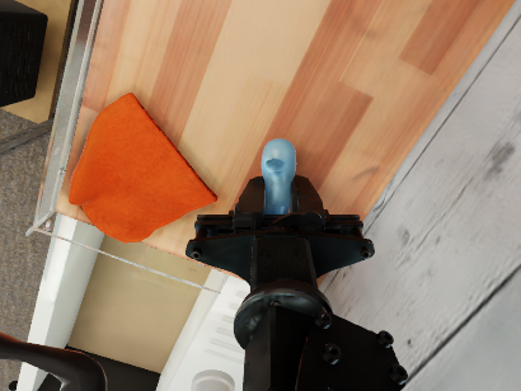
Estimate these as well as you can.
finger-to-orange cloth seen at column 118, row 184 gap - 5.1 inches
